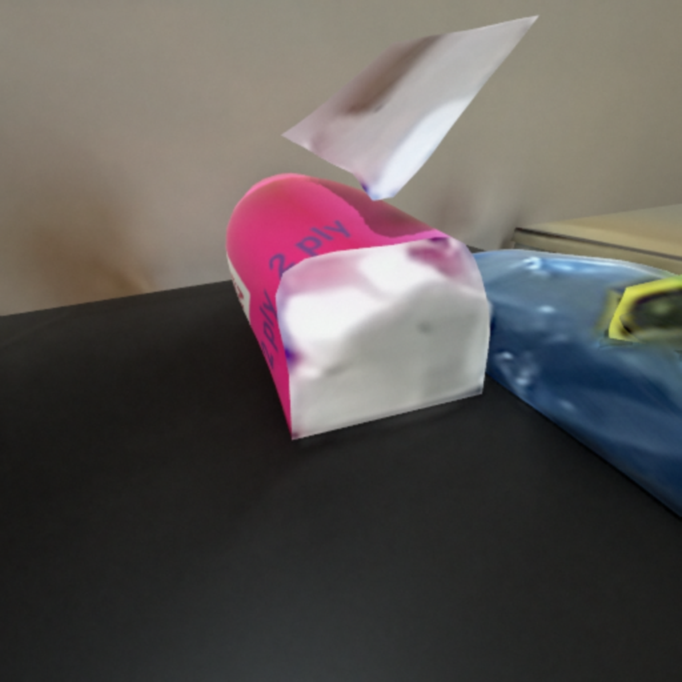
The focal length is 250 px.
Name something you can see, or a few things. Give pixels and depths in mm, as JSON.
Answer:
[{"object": "pink tissue pack", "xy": [416, 332], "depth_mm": 102}]

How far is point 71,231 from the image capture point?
0.649 feet

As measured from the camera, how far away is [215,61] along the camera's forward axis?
0.609 feet

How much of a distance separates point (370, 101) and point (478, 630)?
17.3 centimetres

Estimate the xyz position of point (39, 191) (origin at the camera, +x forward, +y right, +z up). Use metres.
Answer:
(0.181, -0.214, 0.106)

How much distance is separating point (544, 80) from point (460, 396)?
0.431 metres

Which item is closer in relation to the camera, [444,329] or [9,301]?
[444,329]

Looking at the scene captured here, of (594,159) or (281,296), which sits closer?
(281,296)

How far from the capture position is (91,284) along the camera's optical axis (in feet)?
0.719

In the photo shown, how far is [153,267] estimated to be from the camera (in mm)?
232

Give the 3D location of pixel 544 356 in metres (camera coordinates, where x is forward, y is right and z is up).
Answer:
(0.120, 0.096, -0.007)

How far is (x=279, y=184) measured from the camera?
0.456 feet

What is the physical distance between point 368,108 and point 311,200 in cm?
4.2

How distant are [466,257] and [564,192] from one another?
492 millimetres

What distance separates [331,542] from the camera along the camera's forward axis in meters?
0.073

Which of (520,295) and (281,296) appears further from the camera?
(520,295)

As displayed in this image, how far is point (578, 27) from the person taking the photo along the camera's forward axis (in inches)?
11.44

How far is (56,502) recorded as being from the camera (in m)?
0.081
